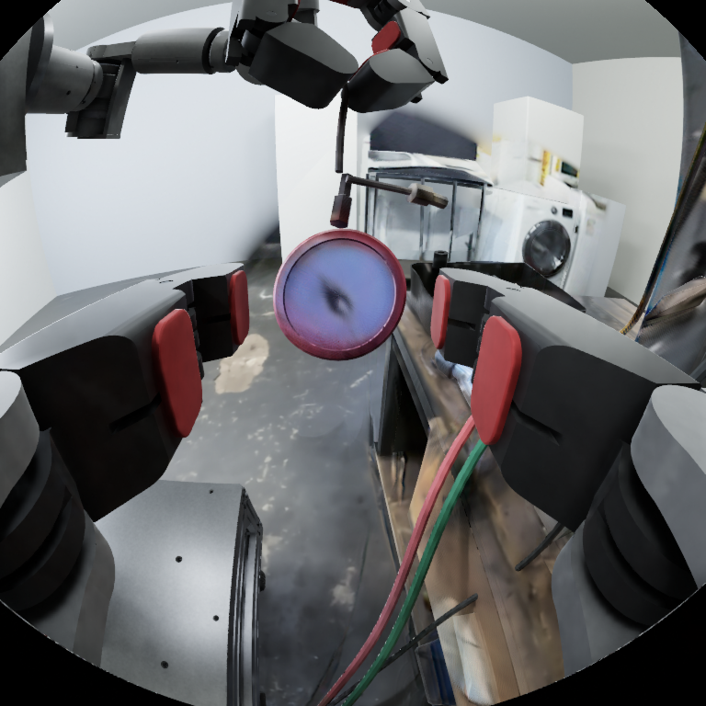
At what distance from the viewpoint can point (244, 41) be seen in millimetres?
115

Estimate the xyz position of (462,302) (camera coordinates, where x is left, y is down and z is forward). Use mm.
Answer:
(-47, -22, 129)

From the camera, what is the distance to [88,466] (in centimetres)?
4.9

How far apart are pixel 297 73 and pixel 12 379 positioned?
192 millimetres

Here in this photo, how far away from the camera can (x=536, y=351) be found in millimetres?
61

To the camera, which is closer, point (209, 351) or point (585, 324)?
point (585, 324)

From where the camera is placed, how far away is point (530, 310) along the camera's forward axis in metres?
0.079

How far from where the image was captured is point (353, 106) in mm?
166

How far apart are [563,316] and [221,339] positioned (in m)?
0.132

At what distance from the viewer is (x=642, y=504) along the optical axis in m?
0.030

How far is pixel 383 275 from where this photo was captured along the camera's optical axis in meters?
0.165

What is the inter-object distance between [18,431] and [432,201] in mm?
205

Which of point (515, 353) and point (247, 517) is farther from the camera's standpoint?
point (247, 517)

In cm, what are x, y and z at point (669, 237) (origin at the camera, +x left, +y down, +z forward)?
(-15.9, -5.8, 9.3)

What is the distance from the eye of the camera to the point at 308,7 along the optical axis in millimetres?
227

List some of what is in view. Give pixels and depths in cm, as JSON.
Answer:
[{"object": "red pressure gauge", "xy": [345, 316], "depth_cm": 16.9}, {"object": "dark grey cable", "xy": [405, 648], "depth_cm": 23.1}]

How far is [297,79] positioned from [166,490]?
2.107 ft

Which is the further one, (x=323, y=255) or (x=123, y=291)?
(x=323, y=255)
